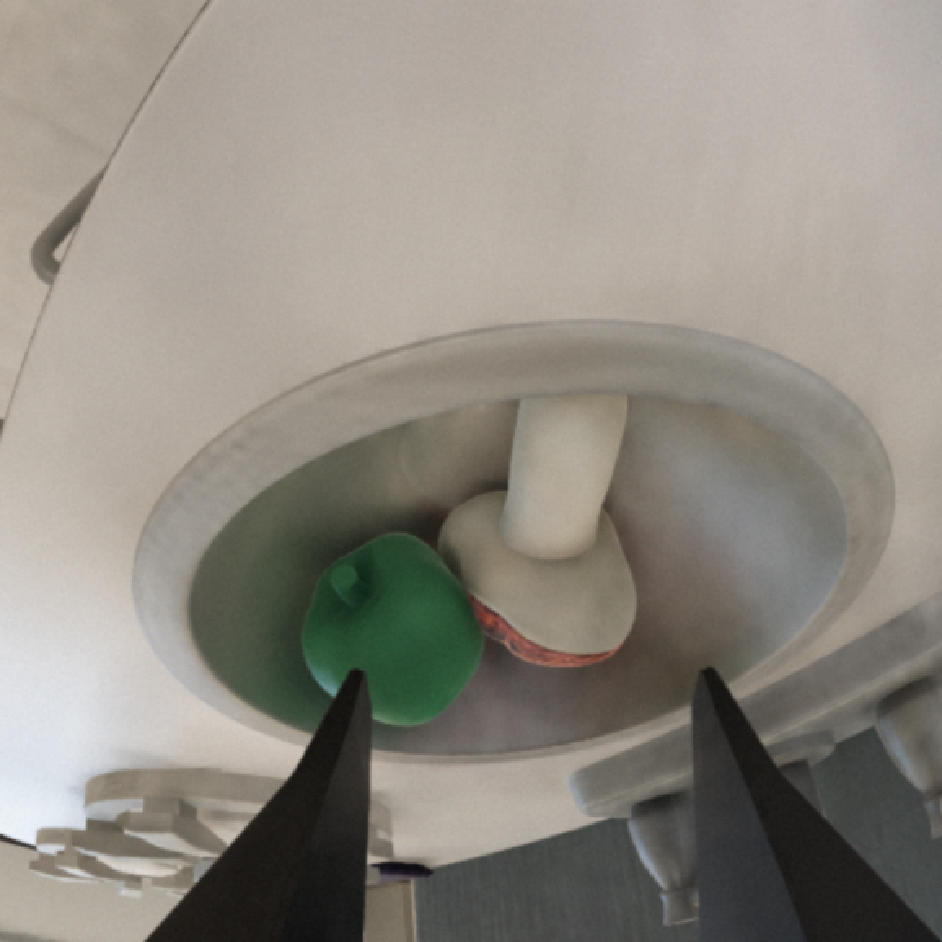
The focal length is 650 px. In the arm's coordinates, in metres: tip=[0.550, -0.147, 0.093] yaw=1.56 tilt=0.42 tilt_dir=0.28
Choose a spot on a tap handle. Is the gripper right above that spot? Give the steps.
Tap handle: at (933, 757)
Going straight down, the gripper lands at: (493, 440)
Error right in the image ≈ 0.116 m
Error up in the image ≈ -0.045 m
Image right, in the arm's axes = (cos(yaw), sin(yaw)) = (cos(1.56), sin(1.56)) = (0.011, 1.000)
Image up, in the arm's axes = (-sin(yaw), cos(yaw)) = (-1.000, 0.011)
Move = error right × image right + error up × image up = 0.116 × (0.011, 1.000) + (-0.045) × (-1.000, 0.011) = (0.046, 0.116) m
New position = tip + move = (0.550, -0.147) + (0.046, 0.116) = (0.596, -0.031) m
Length of the move = √(0.046² + 0.116²) = 0.125 m
Lined up (within 0.02 m)? 0.125 ≥ 0.02, so no
